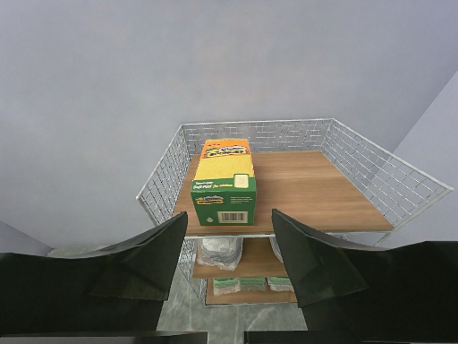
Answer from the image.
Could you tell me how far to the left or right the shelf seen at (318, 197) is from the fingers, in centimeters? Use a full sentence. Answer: Measured left/right from the fingertips, the shelf seen at (318, 197) sits 13.8 cm right.
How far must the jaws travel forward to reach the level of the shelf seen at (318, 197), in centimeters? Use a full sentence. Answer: Only counting the approach direction, the shelf seen at (318, 197) is forward of the fingertip plane by 5.9 cm.
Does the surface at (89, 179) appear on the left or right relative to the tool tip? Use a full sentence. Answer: For alignment with the surface at (89, 179), the direction of travel is left.
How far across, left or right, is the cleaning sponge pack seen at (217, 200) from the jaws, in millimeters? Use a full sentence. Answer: Laterally, the cleaning sponge pack seen at (217, 200) lies away from the gripper tips by 12 mm left.
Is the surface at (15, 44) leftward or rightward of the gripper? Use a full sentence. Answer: From the hand's current position, the surface at (15, 44) is to the left.
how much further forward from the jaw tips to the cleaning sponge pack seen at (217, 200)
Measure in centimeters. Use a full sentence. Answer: In the pointing direction, the distance still to close between the jaws and the cleaning sponge pack seen at (217, 200) is 1.7 cm.
